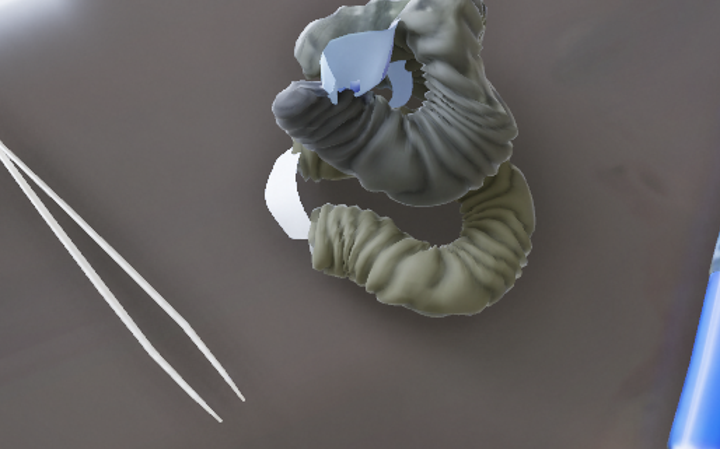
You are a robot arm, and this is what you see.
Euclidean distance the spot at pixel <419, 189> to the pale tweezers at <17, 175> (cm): 9.2
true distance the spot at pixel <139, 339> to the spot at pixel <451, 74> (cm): 9.0
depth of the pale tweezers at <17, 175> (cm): 22.1
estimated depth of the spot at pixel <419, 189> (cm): 20.1
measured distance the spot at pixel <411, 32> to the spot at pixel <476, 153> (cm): 2.8
